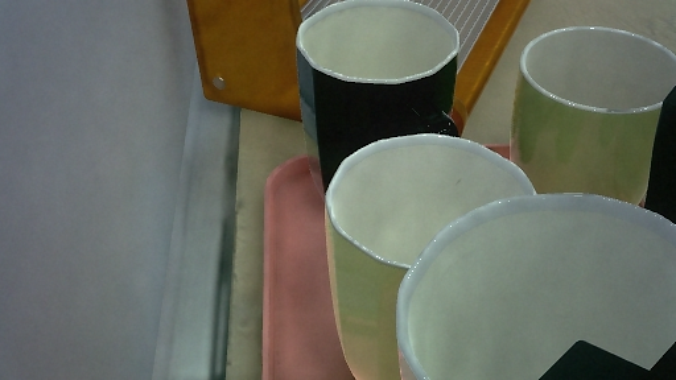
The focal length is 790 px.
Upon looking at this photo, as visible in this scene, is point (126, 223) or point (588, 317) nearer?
point (588, 317)

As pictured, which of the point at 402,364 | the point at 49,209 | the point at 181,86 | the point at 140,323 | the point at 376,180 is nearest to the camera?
the point at 402,364

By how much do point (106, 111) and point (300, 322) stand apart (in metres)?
0.146

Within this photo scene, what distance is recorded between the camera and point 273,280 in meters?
0.430

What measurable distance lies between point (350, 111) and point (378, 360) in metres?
0.126

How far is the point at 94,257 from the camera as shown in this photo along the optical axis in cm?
31.5

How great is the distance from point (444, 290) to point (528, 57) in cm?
22.8

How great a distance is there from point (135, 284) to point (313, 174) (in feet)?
0.398

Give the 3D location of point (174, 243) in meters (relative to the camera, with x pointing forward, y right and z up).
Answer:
(0.485, -0.100, -0.033)

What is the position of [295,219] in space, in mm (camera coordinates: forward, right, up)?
(469, -25, -18)

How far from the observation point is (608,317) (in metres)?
0.239

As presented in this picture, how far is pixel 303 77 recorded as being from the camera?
406 millimetres

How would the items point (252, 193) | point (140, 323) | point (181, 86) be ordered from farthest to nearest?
point (181, 86) > point (252, 193) > point (140, 323)

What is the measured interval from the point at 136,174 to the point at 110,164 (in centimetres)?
5.2

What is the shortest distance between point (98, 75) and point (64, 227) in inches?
3.34

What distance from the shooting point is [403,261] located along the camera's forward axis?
386 millimetres

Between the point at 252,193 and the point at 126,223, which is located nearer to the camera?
the point at 126,223

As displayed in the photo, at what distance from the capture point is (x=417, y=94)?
38.4 cm

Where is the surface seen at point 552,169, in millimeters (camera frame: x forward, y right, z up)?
(404, 110, 10)

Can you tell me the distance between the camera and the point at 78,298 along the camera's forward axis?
0.956 feet

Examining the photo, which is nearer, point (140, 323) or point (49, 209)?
point (49, 209)

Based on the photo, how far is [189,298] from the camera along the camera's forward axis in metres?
0.451

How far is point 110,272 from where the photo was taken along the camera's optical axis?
1.110 feet
